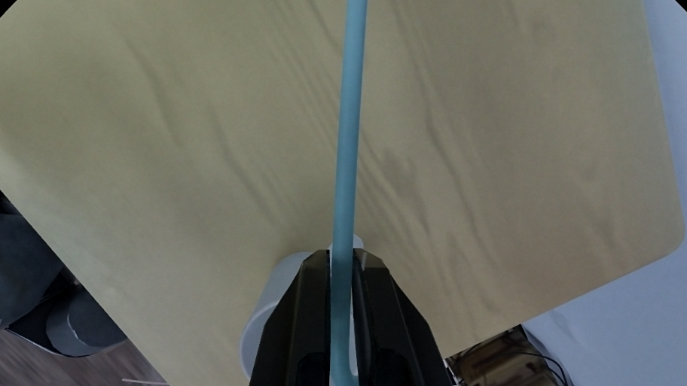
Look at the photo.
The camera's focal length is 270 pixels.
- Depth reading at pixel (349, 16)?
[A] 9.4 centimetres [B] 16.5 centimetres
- A
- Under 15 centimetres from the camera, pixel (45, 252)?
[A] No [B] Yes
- A
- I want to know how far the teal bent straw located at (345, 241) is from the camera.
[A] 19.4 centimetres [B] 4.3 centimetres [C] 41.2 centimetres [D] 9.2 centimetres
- D
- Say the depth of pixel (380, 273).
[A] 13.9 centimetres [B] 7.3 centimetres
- B
